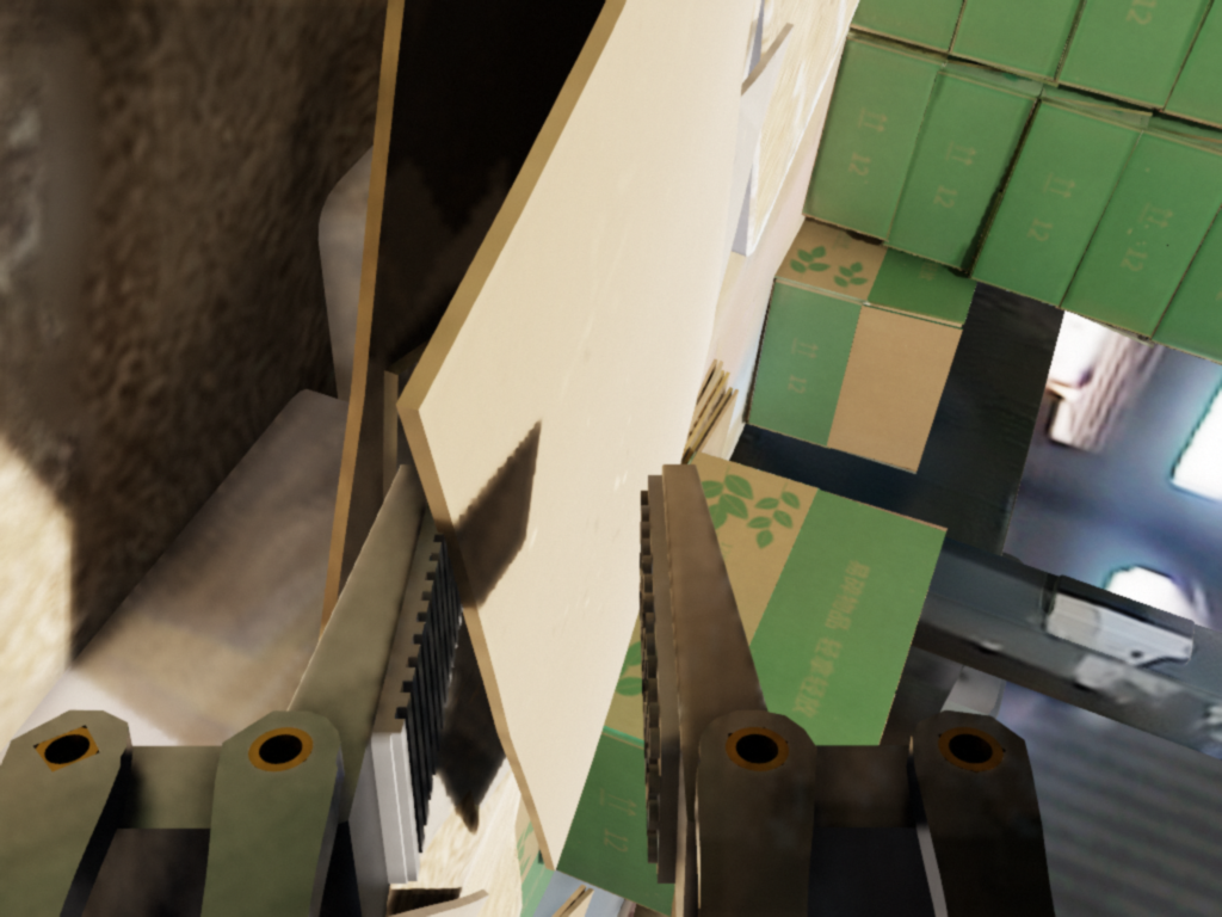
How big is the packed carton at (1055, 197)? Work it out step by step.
True size ~ 19.3 cm
Endpoints: (1014, 293), (1095, 106)
Apparent size = sqrt((1095 - 1014)**2 + (293 - 106)**2) = 204 px
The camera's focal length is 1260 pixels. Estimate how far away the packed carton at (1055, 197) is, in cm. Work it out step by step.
Distance = focal length * true size / apparent size = 1260 * 19.3 / 204 = 119.2 cm
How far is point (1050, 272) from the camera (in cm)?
118.4
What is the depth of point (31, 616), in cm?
25.9
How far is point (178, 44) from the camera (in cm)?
24.0
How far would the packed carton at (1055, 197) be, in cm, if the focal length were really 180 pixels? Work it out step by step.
Distance = focal length * true size / apparent size = 180 * 19.3 / 204 = 17.0 cm
